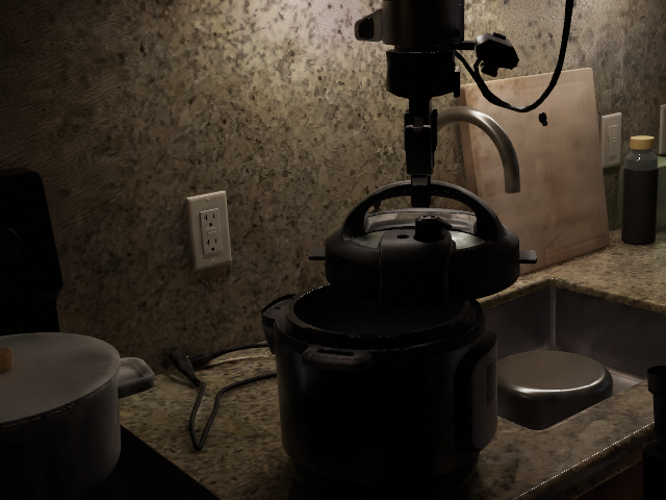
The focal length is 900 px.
1. What distance separates the point at (x=592, y=152) from the camera?
Close to 1.855m.
2. Between the power cord @ (x=181, y=359) and the cookware @ (x=49, y=380), which is at greater depth?
My answer is the power cord.
3. In the actual world, the point at (x=119, y=214) is how far from the dark bottle @ (x=646, y=182)?
Roughly 1.126m.
4. Need to know the nearer one: the pressure cooker lid @ (x=396, y=243) or the dark bottle @ (x=646, y=182).
The pressure cooker lid is the nearer one.
5. Compute the depth of the point at (x=329, y=489) in camera coordinates.
Estimated at 0.972m.
6. Camera distance of the point at (x=664, y=434)?
Roughly 0.613m.
7. Camera-to-point at (x=476, y=319) range?
Roughly 0.995m from the viewpoint.
8. Which is the more distant of the point at (x=313, y=404) and the point at (x=212, y=317)?
It's the point at (x=212, y=317).
